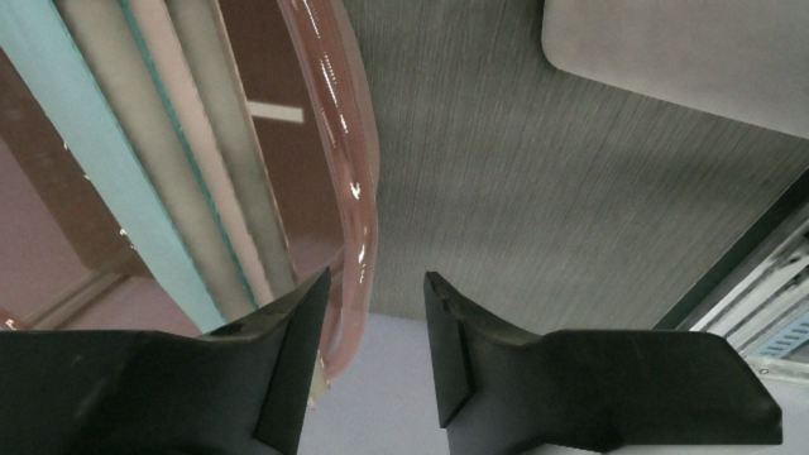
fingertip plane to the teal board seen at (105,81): 1.0 in.
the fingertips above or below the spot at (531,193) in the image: Below.
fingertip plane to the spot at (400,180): 5.2 in.
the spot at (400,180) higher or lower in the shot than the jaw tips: Higher.
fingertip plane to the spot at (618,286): 3.2 in.
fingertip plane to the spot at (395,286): 3.8 in.
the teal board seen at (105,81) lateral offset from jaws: 3.6 in to the left.
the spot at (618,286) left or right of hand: Right.
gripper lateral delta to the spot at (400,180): 0.3 in to the right.
